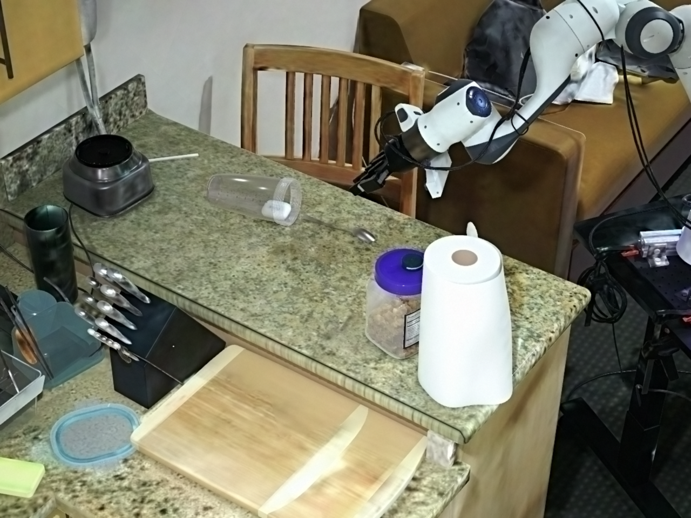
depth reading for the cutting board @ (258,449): 2.5 m
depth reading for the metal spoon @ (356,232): 2.8 m
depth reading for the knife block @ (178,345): 2.5 m
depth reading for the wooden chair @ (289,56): 3.3 m
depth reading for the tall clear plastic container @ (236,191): 2.8 m
